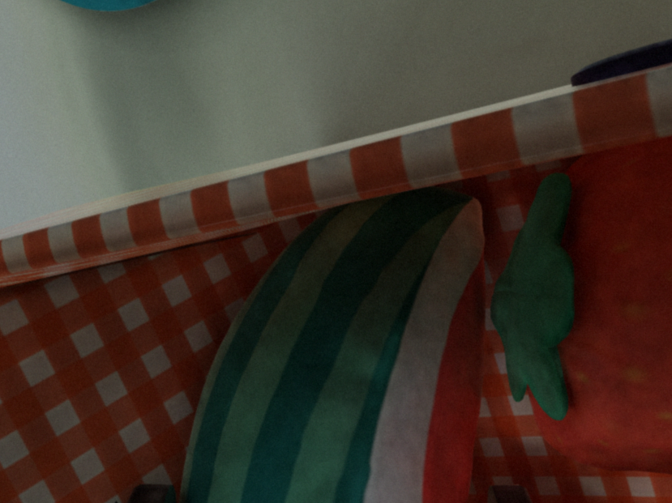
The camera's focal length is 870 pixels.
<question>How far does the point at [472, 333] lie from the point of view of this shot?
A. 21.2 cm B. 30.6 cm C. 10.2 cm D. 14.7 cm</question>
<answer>D</answer>
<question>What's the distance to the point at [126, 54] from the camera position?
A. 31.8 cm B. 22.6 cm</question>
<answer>B</answer>
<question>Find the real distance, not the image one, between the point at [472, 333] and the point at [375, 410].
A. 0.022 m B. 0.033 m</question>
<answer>A</answer>
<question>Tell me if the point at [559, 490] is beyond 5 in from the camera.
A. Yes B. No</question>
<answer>A</answer>
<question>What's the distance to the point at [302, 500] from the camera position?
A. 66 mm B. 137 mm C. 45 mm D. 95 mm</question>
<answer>B</answer>
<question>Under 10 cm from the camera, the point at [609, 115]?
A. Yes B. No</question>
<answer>A</answer>
